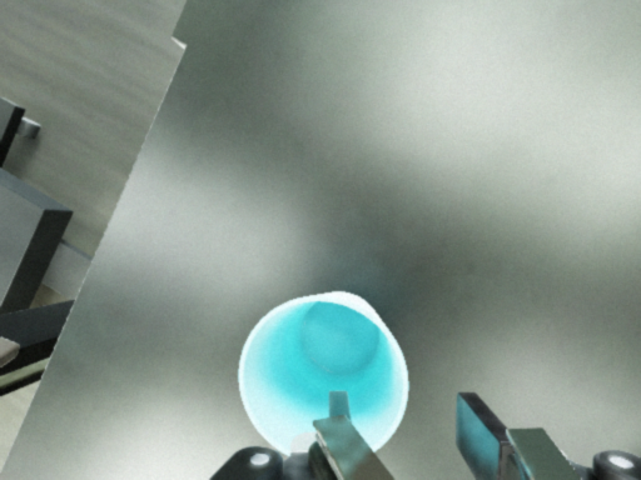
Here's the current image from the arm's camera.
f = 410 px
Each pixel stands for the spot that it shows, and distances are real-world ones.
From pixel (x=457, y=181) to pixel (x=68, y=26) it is one hundred twenty-four centimetres.
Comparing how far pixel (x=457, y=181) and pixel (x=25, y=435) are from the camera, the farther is pixel (x=25, y=435).
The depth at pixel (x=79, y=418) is thirty centimetres.
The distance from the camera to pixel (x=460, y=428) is fifteen centimetres.
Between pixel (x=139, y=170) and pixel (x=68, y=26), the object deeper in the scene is pixel (x=68, y=26).
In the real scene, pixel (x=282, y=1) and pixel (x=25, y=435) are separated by thirty-six centimetres, point to point.
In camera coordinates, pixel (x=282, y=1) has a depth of twenty-seven centimetres.
